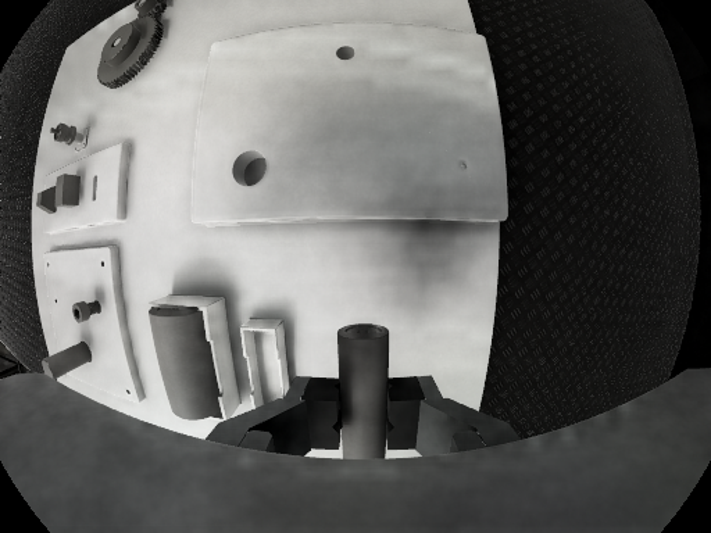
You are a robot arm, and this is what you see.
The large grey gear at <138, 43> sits 10.7cm from the camera.
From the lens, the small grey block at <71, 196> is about 11.4cm away.
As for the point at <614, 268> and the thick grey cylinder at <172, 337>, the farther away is the point at <614, 268>.
